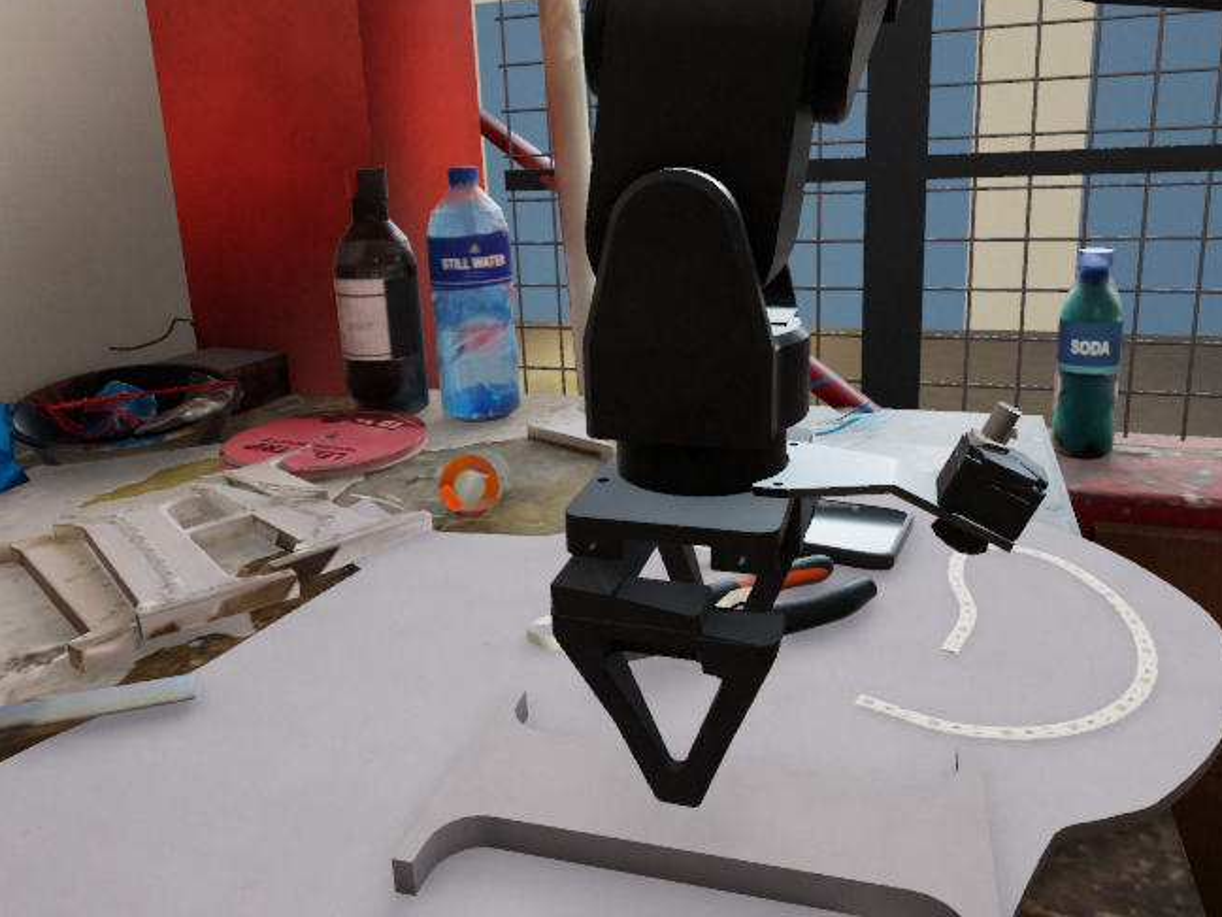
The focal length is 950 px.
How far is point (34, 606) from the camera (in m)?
0.588
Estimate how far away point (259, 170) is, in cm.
102.0
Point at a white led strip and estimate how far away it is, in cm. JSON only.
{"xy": [1132, 700], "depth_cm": 42.6}
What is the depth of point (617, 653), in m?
0.298
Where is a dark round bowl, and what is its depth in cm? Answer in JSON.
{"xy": [151, 425], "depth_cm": 87.4}
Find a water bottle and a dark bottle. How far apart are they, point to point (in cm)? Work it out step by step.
Water bottle: at (489, 363), depth ≈ 91.2 cm
Dark bottle: at (383, 353), depth ≈ 93.5 cm
Difference across the image ≈ 10.7 cm
Depth difference = 93.5 − 91.2 = 2.3 cm
Distance = √(difference across the image² + depth difference²) = √(10.7² + 2.3²) = 10.9 cm
